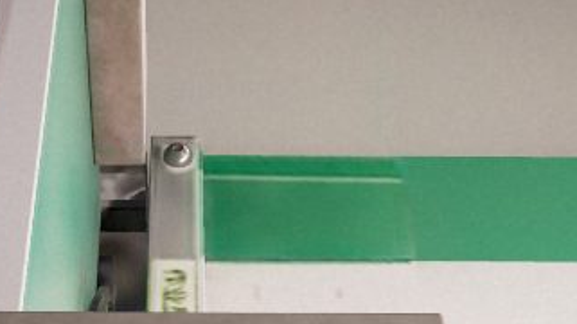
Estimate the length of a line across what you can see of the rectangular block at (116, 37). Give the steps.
True span ~ 2.5 cm
Opposite edges: (86, 38), (145, 37)
Span in the image = sqrt((145 - 86)**2 + (38 - 37)**2) = 59 px
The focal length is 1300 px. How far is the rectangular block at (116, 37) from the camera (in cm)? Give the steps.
Depth = focal length * true span / span in the image = 1300 * 2.5 / 59 = 55.1 cm
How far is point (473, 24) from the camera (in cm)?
92.6
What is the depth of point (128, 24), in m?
0.552
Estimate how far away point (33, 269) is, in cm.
34.5
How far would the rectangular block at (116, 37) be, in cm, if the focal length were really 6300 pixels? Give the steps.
Depth = focal length * true span / span in the image = 6300 * 2.5 / 59 = 266.9 cm
